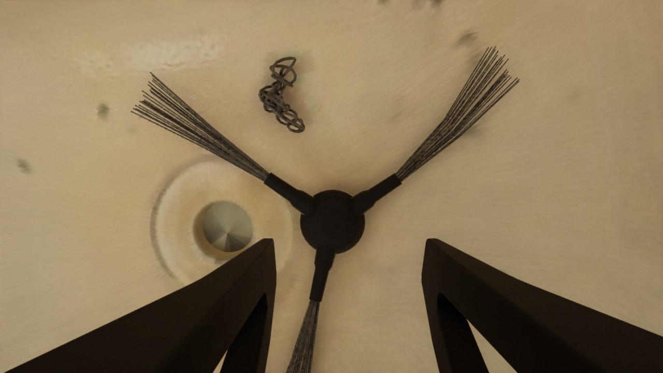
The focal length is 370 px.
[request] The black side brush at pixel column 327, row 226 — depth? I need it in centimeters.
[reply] 14.1
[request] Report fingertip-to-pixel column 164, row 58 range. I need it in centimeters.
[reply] 10.9
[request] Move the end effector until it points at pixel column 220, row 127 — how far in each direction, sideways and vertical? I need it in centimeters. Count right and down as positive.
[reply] (-5.2, -1.5)
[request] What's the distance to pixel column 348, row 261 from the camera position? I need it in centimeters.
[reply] 16.4
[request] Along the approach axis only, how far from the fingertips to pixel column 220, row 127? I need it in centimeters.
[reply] 7.1
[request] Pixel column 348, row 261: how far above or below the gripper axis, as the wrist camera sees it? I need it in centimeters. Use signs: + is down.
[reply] 4.0
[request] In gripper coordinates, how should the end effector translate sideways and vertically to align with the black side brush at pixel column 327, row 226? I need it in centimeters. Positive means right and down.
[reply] (-0.6, 1.4)
